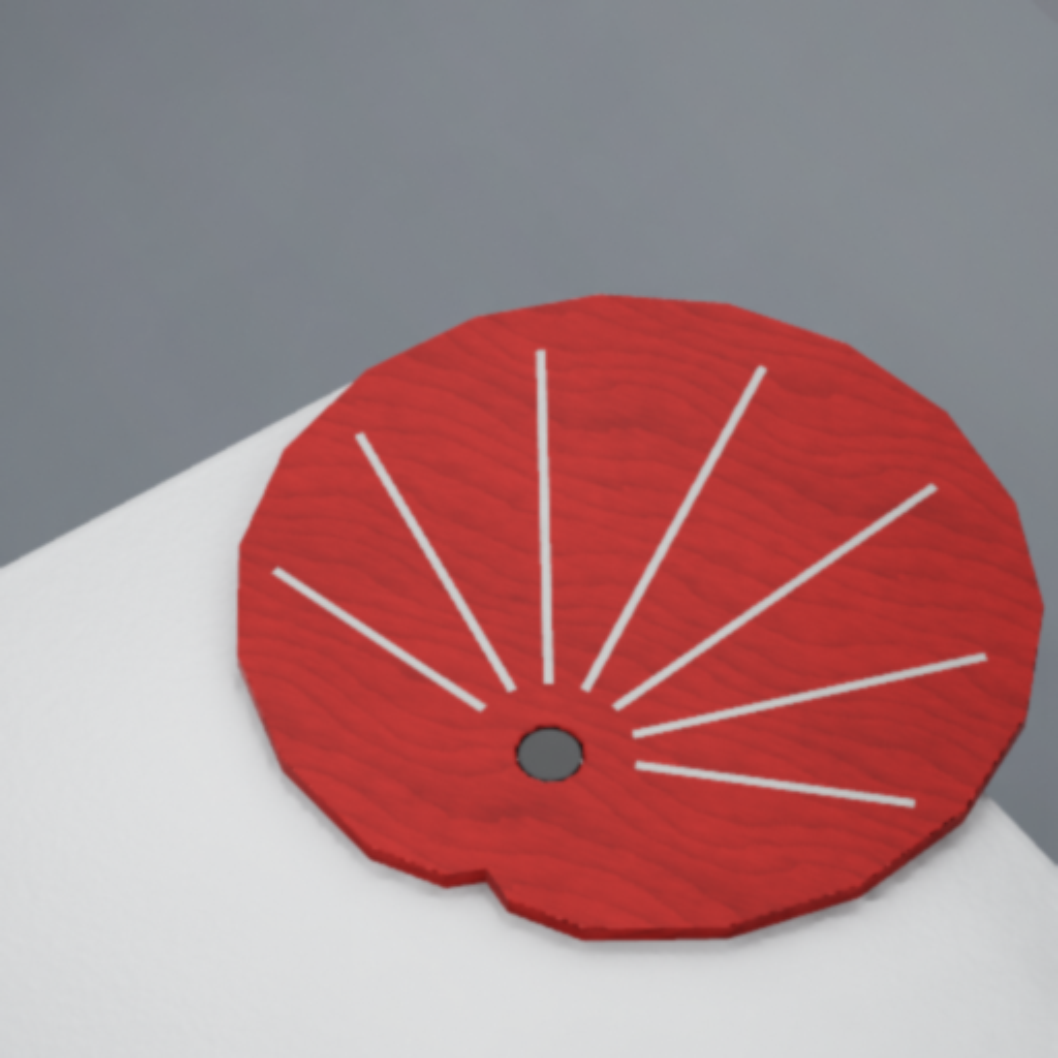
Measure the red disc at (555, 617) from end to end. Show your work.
Actual size ~ 17.2 cm
Edge pixels: (238, 617), (1043, 617)
Apparent size = 1043 - 238 = 805 px
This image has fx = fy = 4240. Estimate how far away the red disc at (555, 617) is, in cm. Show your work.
Depth = focal length * actual size / apparent size = 4240 * 17.2 / 805 = 90.6 cm
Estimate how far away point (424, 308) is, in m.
2.008
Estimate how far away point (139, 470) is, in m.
1.945
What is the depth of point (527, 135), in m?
2.080
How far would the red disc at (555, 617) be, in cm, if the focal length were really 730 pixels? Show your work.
Depth = focal length * actual size / apparent size = 730 * 17.2 / 805 = 15.6 cm
